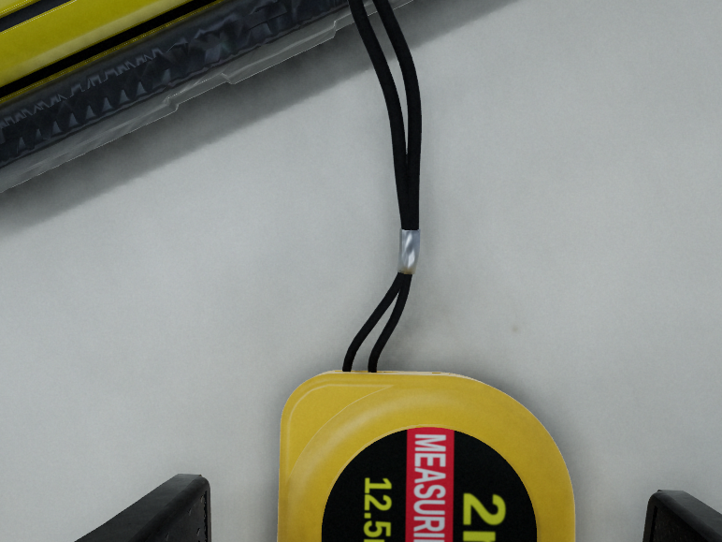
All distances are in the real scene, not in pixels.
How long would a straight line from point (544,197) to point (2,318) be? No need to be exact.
12 cm
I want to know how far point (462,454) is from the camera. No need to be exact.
13 cm
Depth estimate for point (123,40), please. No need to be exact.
14 cm
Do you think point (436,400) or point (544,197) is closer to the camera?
point (436,400)
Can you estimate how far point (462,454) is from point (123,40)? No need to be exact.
11 cm
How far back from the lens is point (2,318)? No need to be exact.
15 cm
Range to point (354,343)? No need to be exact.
14 cm
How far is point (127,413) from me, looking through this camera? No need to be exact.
15 cm
